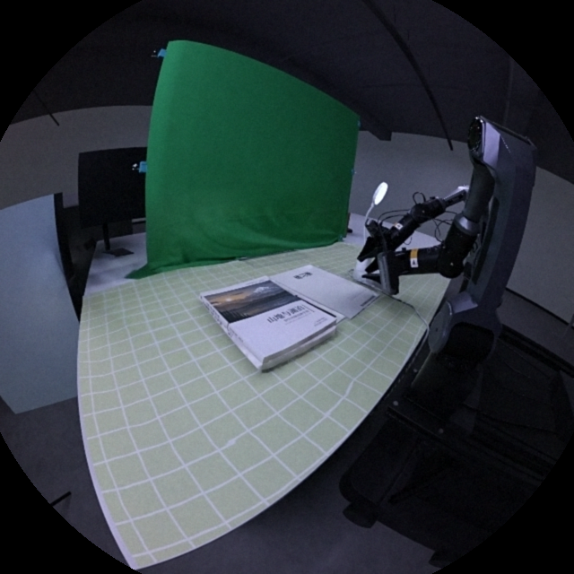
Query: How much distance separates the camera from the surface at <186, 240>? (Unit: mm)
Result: Roughly 637 mm.
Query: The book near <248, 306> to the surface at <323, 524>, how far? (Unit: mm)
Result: Roughly 910 mm.
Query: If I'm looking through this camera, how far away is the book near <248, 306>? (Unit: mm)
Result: Roughly 448 mm.
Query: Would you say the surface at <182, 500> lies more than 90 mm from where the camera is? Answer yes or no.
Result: Yes.
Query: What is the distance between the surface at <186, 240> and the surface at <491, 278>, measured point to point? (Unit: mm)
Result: Roughly 730 mm.
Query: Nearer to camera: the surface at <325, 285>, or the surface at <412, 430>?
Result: The surface at <412, 430>.
